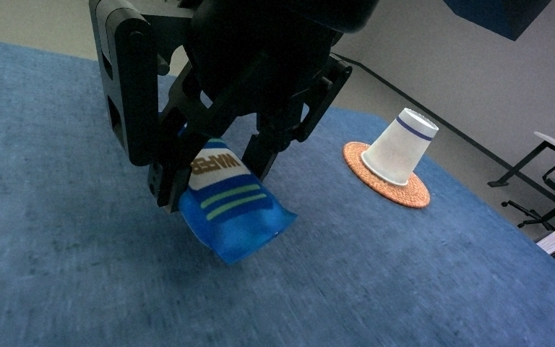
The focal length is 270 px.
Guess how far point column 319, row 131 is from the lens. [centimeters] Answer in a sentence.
The depth is 46.1 centimetres.
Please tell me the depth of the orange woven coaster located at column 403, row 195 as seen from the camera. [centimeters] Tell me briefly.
38.6 centimetres or so.
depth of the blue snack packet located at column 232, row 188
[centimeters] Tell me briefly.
Looks like 16.1 centimetres.
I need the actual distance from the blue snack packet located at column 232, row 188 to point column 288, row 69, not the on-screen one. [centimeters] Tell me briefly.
Just about 7.5 centimetres.
